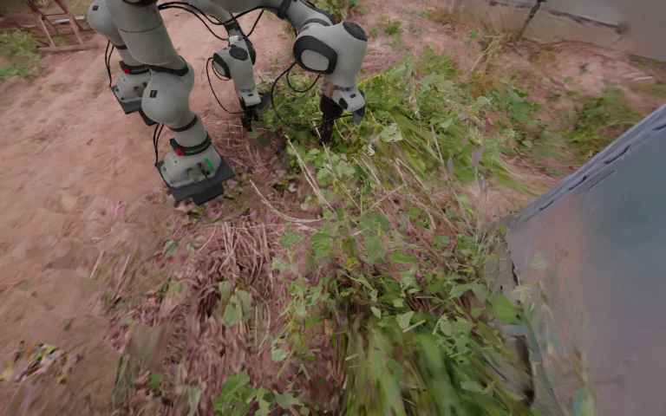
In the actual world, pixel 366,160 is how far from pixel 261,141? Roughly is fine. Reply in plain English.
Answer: ~2 feet
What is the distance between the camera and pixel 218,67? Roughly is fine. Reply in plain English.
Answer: It's 4 feet away.
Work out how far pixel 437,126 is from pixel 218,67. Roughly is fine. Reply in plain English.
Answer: Roughly 3 feet in a straight line.
